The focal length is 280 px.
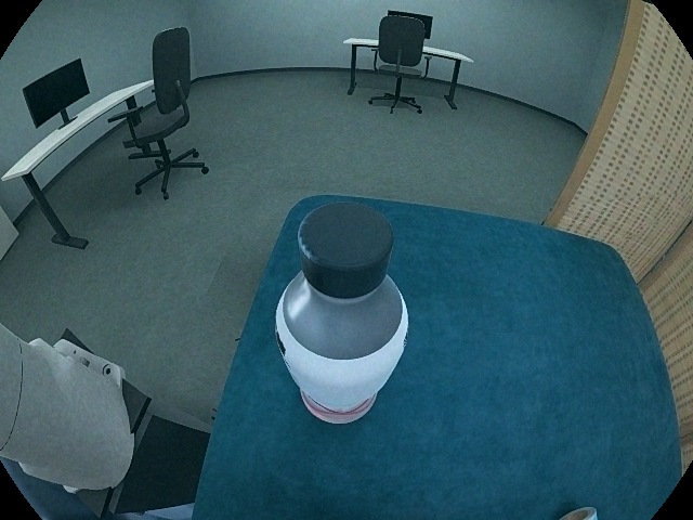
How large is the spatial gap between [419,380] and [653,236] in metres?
0.75

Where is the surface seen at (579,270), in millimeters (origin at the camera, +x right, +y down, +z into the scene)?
(404, 18, 357)

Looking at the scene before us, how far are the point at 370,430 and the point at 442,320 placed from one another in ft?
0.48

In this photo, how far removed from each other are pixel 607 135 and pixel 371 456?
0.62 m

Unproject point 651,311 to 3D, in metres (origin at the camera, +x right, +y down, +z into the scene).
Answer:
(0.897, 0.151, 0.439)

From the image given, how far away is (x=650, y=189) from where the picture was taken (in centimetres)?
32.1

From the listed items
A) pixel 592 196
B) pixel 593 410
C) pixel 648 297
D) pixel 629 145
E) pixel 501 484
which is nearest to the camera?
pixel 501 484

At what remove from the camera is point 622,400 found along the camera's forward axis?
0.21 m

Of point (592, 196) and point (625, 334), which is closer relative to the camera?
point (625, 334)

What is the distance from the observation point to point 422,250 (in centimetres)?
36.9

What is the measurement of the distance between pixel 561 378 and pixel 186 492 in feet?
1.78

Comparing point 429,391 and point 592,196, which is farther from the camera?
point 592,196

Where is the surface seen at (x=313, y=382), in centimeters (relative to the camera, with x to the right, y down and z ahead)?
(-1.4, 5.3, 11.1)

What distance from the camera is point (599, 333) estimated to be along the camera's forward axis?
10.95 inches

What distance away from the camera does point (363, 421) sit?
0.741ft

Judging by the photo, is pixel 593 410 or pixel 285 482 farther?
pixel 593 410

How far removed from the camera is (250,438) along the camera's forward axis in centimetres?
20.8

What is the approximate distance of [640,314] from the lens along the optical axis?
293mm

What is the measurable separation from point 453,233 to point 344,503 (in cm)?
37.2

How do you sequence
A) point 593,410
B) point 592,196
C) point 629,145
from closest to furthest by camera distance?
point 593,410
point 629,145
point 592,196

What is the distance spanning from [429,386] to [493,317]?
123mm

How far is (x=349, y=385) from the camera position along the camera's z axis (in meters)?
0.11

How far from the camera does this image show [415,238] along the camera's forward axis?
1.258ft
